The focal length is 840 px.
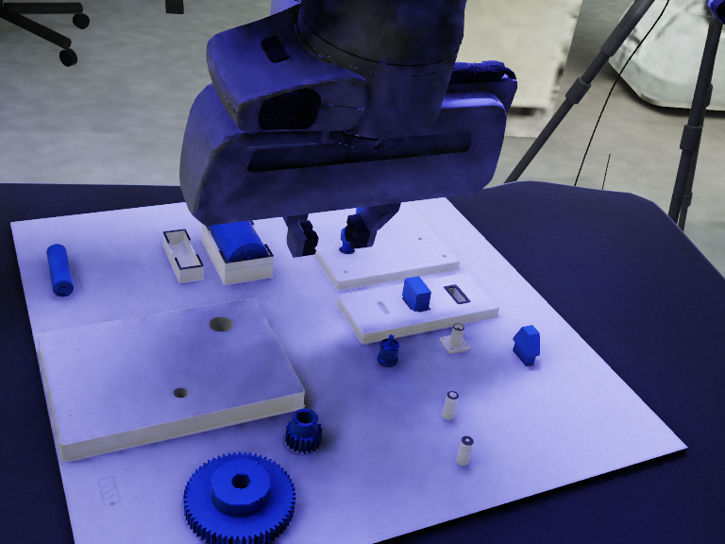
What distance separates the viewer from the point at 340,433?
1.750ft

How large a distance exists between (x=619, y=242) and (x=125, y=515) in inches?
20.30

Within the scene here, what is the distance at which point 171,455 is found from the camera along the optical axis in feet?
1.649

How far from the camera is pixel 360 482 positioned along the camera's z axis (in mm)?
503

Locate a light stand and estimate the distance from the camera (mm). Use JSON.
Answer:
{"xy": [680, 204], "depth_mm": 1568}

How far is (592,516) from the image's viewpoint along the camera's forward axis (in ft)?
1.673

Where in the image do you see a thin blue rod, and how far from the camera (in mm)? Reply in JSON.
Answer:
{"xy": [65, 283], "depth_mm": 609}

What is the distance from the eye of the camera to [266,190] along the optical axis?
18.94 inches

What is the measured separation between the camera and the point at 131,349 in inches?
21.86

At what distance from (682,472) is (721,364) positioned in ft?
0.440

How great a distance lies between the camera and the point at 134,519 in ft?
1.517

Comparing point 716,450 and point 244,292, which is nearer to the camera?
point 716,450

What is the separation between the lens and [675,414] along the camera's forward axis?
0.595m

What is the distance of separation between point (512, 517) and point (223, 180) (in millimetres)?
260

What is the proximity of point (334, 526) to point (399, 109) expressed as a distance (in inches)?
9.19

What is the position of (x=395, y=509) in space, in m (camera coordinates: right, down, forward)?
(0.019, 0.138, 0.489)

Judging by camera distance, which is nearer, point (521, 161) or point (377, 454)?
point (377, 454)

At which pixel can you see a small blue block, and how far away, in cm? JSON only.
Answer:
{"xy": [530, 339], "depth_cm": 59.9}

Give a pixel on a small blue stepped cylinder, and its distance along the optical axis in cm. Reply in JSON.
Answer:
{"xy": [385, 356], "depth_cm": 58.8}

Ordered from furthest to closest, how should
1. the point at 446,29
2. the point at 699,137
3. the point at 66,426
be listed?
the point at 699,137, the point at 66,426, the point at 446,29

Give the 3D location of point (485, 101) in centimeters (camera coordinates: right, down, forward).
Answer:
(7.4, -10.2, 50.2)
